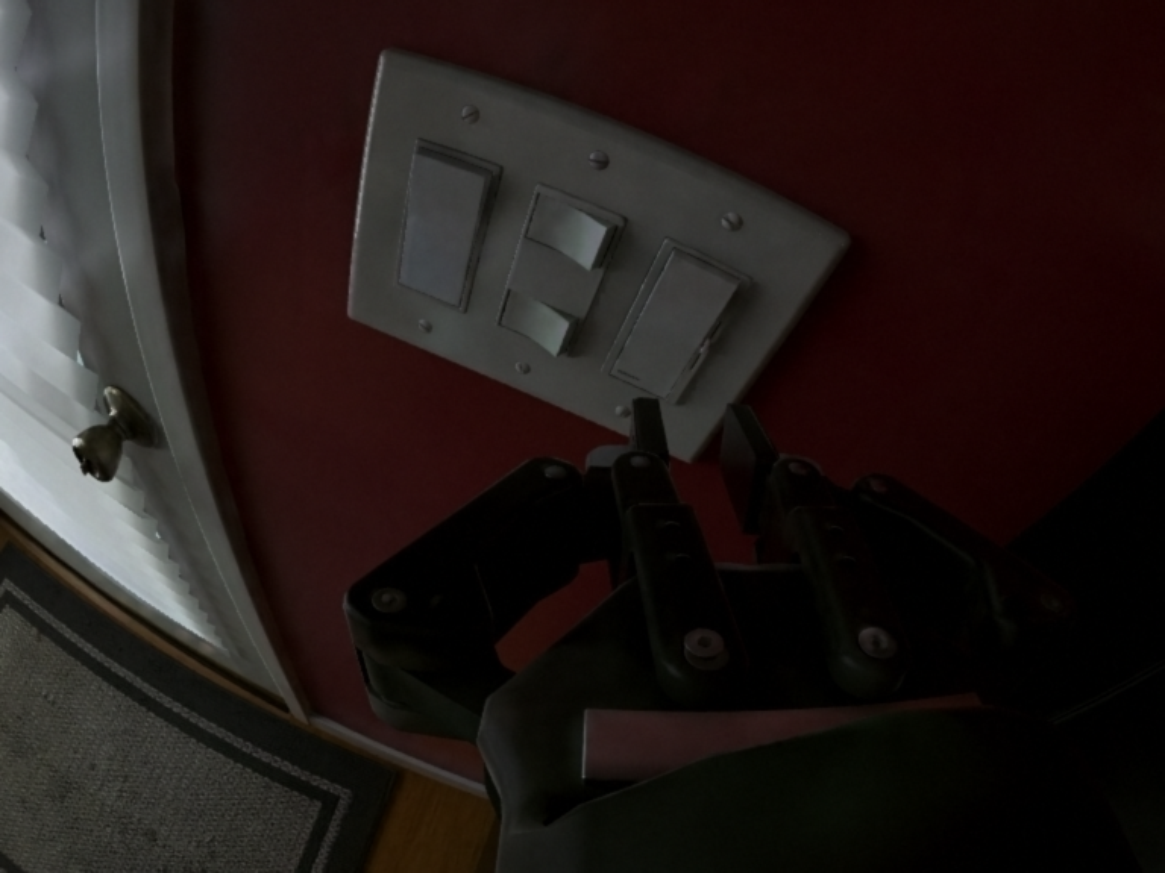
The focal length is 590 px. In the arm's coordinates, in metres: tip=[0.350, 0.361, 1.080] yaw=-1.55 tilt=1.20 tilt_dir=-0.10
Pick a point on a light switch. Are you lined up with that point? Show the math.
Light switch: pixel (707, 291)
Spot straight below the gripper: (416, 793)
Gap right in the image ~ 0.003 m
Gap up in the image ~ 0.048 m
Image right, in the arm's axes = (cos(yaw), sin(yaw)) = (cos(-1.55), sin(-1.55)) = (0.021, -1.000)
Image up, in the arm's axes = (-sin(yaw), cos(yaw)) = (1.000, 0.021)
Move = gap right * image right + gap up * image up = 0.003 * (0.021, -1.000) + 0.048 * (1.000, 0.021) = (0.048, -0.002) m
Target = tip + move = (0.350, 0.361) + (0.048, -0.002) = (0.398, 0.359) m
Length of the move = sqrt(0.048**2 + (-0.002)**2) = 0.048 m
Lined up (within 0.02 m)? 0.048 >= 0.02, so no
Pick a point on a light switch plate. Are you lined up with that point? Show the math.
Light switch plate: pixel (660, 178)
Spot straight below the gripper: (416, 793)
Gap right in the image ~ -0.025 m (measured in the arm's xy plane; from this camera angle, the point appears right of the landing spot)
Gap up in the image ~ 0.061 m
Image right, in the arm's axes = (cos(yaw), sin(yaw)) = (cos(-1.55), sin(-1.55)) = (0.021, -1.000)
Image up, in the arm's axes = (-sin(yaw), cos(yaw)) = (1.000, 0.021)
Move = gap right * image right + gap up * image up = -0.025 * (0.021, -1.000) + 0.061 * (1.000, 0.021) = (0.060, 0.026) m
Target = tip + move = (0.350, 0.361) + (0.060, 0.026) = (0.410, 0.387) m
Length of the move = sqrt(0.060**2 + 0.026**2) = 0.065 m
Lined up (within 0.02 m)? 0.065 >= 0.02, so no
